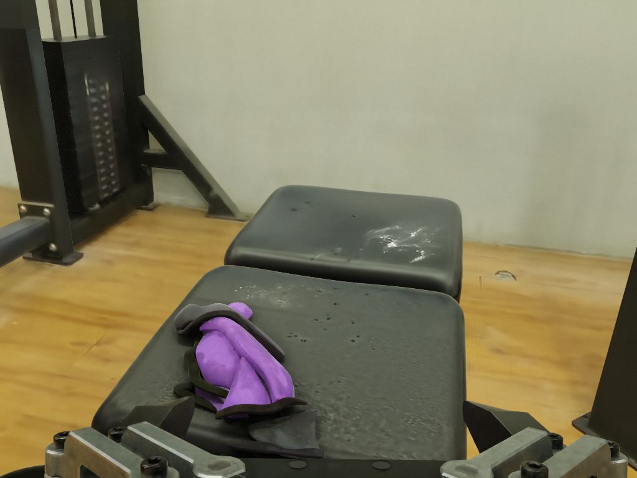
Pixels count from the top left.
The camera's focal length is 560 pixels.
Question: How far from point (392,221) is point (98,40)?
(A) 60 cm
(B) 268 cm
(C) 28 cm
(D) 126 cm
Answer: D

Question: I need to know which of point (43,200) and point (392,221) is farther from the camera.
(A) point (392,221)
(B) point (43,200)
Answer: B

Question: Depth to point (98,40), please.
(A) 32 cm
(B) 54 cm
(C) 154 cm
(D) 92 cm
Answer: C

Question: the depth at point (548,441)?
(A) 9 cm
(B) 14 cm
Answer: B

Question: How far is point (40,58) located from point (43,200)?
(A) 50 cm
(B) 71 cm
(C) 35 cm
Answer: C

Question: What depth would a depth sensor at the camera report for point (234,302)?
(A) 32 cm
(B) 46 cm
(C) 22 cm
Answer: B

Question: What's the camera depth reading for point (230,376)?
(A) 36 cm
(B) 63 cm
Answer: A

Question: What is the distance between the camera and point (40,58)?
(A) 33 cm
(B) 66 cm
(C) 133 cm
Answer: C

